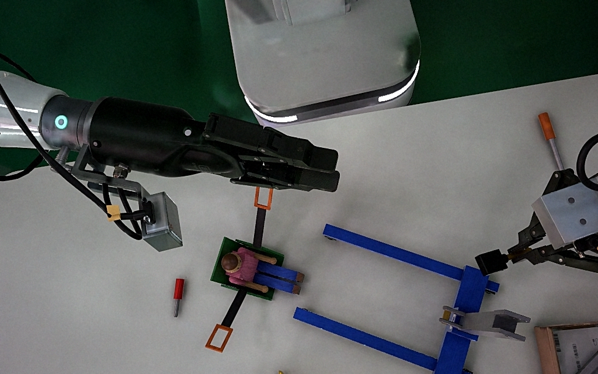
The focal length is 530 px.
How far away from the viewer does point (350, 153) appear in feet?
2.68

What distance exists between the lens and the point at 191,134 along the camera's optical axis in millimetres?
501

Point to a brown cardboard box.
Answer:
[551, 356]

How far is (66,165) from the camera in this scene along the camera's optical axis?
0.54m

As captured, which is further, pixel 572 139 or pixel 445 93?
pixel 445 93

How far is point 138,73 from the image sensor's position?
1756mm

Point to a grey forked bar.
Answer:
[498, 326]

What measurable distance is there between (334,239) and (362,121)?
193mm

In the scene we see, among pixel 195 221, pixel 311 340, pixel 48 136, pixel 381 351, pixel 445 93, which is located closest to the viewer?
pixel 48 136

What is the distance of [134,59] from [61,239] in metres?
1.08

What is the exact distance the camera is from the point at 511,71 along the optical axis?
5.248ft

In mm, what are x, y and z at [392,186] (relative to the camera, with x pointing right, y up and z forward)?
(140, 1, 796)

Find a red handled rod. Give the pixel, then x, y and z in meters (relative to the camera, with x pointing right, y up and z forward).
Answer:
[176,293], at (-0.182, -0.158, 0.783)

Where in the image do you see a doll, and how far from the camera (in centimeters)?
(240, 269), 73.0 centimeters

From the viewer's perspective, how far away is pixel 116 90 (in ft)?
5.74

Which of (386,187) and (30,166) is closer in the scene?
(30,166)

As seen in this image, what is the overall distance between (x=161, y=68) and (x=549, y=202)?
151.6 centimetres

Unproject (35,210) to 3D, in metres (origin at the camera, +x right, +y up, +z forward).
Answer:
(-0.427, -0.038, 0.857)

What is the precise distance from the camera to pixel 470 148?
79.5cm

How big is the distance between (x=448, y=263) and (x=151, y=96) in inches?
49.73

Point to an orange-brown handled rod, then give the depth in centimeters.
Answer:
(543, 123), 77.8 centimeters

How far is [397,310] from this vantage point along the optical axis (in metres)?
0.75
